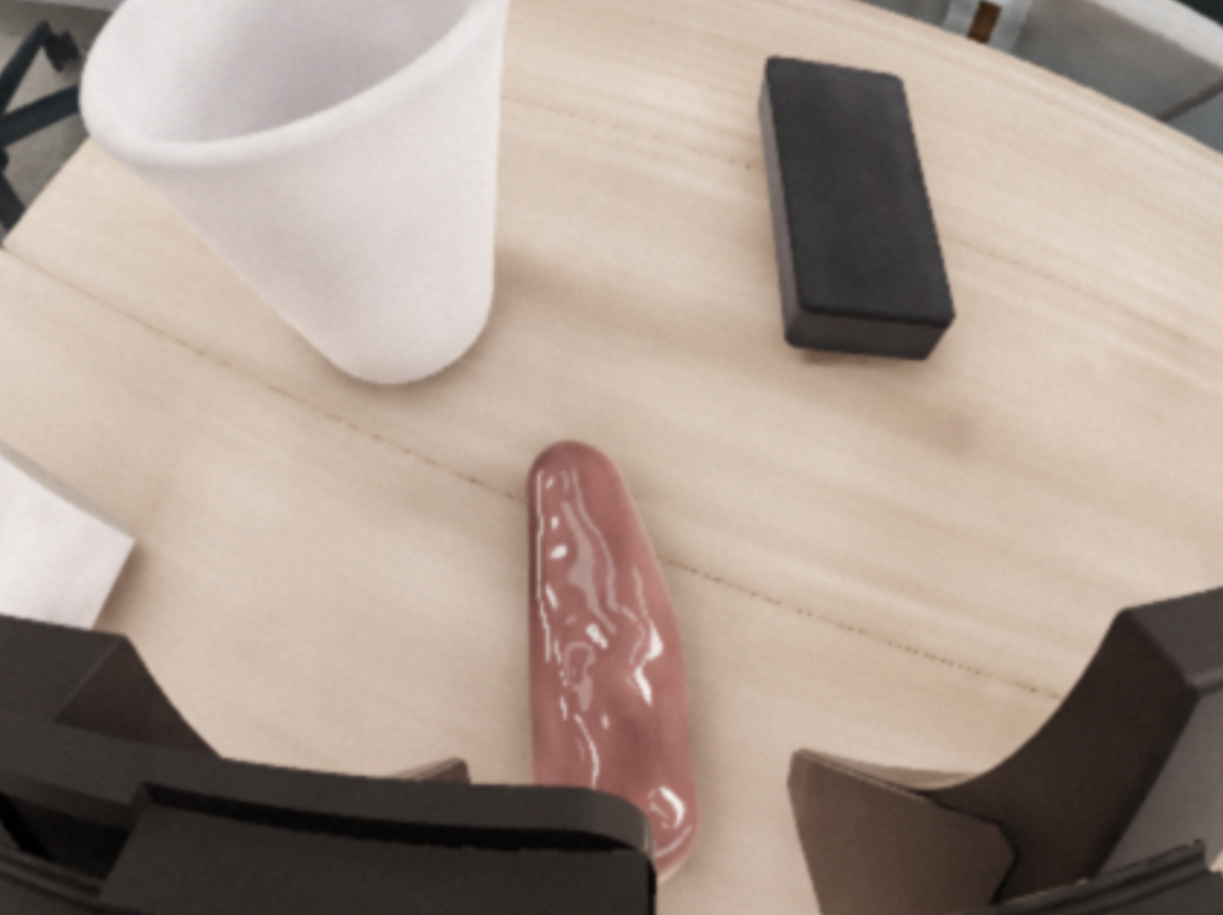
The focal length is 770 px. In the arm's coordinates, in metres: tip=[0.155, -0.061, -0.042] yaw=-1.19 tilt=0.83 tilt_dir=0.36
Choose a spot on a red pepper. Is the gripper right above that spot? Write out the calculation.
Red pepper: at (599, 628)
Spot straight below the gripper: (627, 772)
Gap right in the image ≈ -0.006 m
Gap up in the image ≈ 0.035 m
Image right, in the arm's axes = (cos(yaw), sin(yaw)) = (cos(-1.19), sin(-1.19)) = (0.372, -0.928)
Image up, in the arm's axes = (-sin(yaw), cos(yaw)) = (0.928, 0.372)
Move = gap right × image right + gap up × image up = -0.006 × (0.372, -0.928) + 0.035 × (0.928, 0.372) = (0.030, 0.019) m
New position = tip + move = (0.155, -0.061) + (0.030, 0.019) = (0.185, -0.042) m
Length of the move = √(0.030² + 0.019²) = 0.036 m
Lined up (within 0.02 m)? 0.036 ≥ 0.02, so no
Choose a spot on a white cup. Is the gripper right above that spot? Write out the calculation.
White cup: at (306, 108)
Spot straight below the gripper: (627, 772)
Gap right in the image ≈ -0.096 m
Gap up in the image ≈ 0.184 m
Image right, in the arm's axes = (cos(yaw), sin(yaw)) = (cos(-1.19), sin(-1.19)) = (0.372, -0.928)
Image up, in the arm's axes = (-sin(yaw), cos(yaw)) = (0.928, 0.372)
Move = gap right × image right + gap up × image up = -0.096 × (0.372, -0.928) + 0.184 × (0.928, 0.372) = (0.135, 0.158) m
New position = tip + move = (0.155, -0.061) + (0.135, 0.158) = (0.290, 0.097) m
Length of the move = √(0.135² + 0.158²) = 0.208 m
Lined up (within 0.02 m)? 0.208 ≥ 0.02, so no
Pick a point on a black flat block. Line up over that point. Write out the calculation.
Black flat block: at (855, 196)
Spot straight below the gripper: (627, 772)
Gap right in the image ≈ 0.084 m
Gap up in the image ≈ 0.175 m
Image right, in the arm's axes = (cos(yaw), sin(yaw)) = (cos(-1.19), sin(-1.19)) = (0.372, -0.928)
Image up, in the arm's axes = (-sin(yaw), cos(yaw)) = (0.928, 0.372)
Move = gap right × image right + gap up × image up = 0.084 × (0.372, -0.928) + 0.175 × (0.928, 0.372) = (0.194, -0.013) m
New position = tip + move = (0.155, -0.061) + (0.194, -0.013) = (0.349, -0.074) m
Length of the move = √(0.194² + (-0.013)²) = 0.194 m
Lined up before moving (within 0.02 m)? 0.194 ≥ 0.02, so no
